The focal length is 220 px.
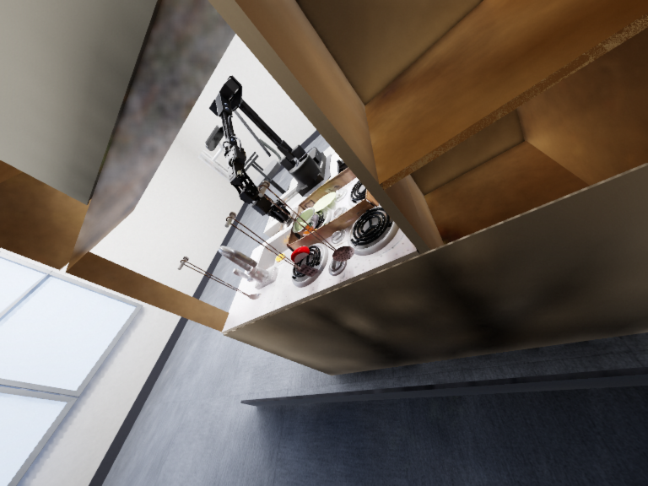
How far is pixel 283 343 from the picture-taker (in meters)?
0.737

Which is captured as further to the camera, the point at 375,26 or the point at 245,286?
the point at 245,286

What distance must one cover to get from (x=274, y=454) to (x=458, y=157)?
1.367 metres

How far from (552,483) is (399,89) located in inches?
35.50

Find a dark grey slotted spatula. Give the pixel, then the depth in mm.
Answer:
(310,271), 470 mm

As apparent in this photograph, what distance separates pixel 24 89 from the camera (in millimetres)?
232

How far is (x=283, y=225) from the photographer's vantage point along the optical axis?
2.136 ft

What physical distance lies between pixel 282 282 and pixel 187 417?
1.801 metres

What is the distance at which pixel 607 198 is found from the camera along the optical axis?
0.270 metres

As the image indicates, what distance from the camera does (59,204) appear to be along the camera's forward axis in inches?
21.62

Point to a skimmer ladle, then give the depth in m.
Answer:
(349,252), 0.407 m

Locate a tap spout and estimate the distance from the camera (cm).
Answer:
(224, 251), 55.6 cm

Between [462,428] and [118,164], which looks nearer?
[118,164]

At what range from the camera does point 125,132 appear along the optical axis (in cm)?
28.0

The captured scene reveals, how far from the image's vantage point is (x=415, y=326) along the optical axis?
570 mm

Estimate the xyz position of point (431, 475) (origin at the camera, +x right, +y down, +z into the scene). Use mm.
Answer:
(299, 647, 607)

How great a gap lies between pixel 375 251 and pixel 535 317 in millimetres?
408

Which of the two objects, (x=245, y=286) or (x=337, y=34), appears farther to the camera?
(x=245, y=286)

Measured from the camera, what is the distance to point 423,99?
33.4 cm

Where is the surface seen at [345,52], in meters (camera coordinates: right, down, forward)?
(0.045, -0.401, 0.459)
